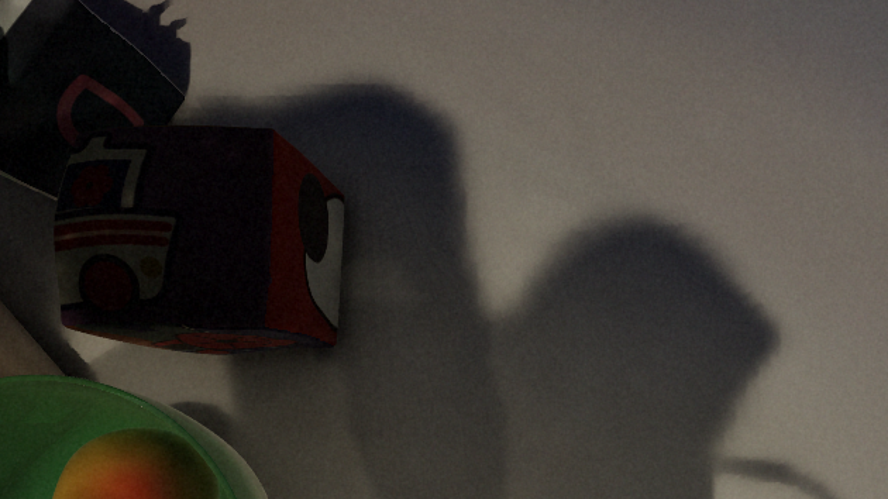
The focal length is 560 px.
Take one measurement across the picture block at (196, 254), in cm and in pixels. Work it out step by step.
Real span ≈ 9.1 cm
Edges: (192, 352), (203, 125)
Span in the image = √((203 - 192)² + (352 - 125)²) = 227 px
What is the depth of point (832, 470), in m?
0.266
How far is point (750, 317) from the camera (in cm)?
27.7
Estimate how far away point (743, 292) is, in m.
0.279
